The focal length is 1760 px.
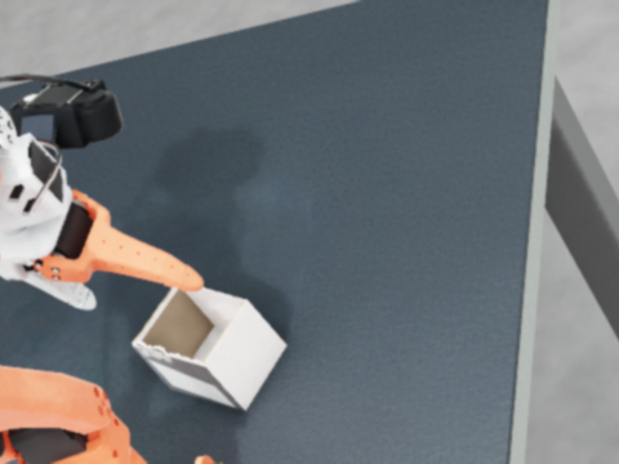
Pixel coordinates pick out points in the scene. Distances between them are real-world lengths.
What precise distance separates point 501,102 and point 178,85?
0.268 m

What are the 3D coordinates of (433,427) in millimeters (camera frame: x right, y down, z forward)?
(69, 108, 970)

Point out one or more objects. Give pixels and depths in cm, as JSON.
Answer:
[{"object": "box", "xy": [206, 326], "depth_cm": 108.8}]

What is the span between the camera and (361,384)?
1013 millimetres

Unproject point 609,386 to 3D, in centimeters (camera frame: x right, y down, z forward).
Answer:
(31.6, 16.3, 185.3)

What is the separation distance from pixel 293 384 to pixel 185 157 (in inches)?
9.35

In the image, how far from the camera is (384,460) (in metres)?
0.971

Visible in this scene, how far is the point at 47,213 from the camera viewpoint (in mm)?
945

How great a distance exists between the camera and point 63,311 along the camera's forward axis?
116.8 cm

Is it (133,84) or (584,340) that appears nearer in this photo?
(133,84)

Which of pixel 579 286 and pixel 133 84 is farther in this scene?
pixel 579 286

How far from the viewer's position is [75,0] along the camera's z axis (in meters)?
2.760

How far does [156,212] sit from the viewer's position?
3.900 feet

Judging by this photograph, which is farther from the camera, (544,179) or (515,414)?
(544,179)

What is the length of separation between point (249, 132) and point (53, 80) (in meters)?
0.236

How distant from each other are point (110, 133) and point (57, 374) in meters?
0.180

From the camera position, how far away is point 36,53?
2716 mm

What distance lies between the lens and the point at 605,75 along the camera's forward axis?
7.023ft
